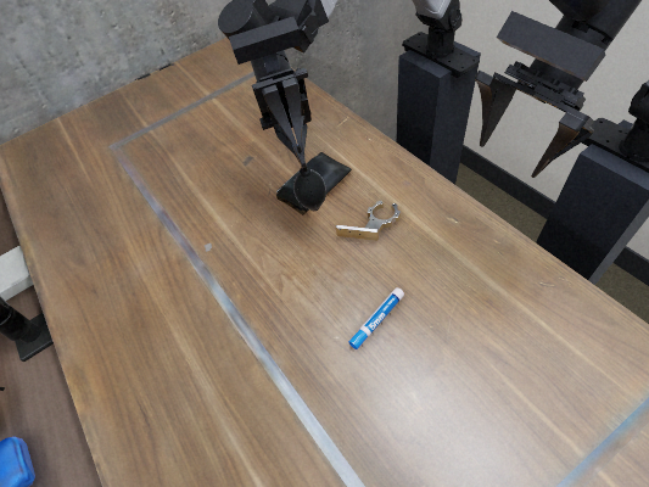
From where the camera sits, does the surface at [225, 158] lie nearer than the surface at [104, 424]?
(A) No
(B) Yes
A
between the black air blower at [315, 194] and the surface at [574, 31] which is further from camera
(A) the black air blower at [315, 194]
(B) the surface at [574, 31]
A
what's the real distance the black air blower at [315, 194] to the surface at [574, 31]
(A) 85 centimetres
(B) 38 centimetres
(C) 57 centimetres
B
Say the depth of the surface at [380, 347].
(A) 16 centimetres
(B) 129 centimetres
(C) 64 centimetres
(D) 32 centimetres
C
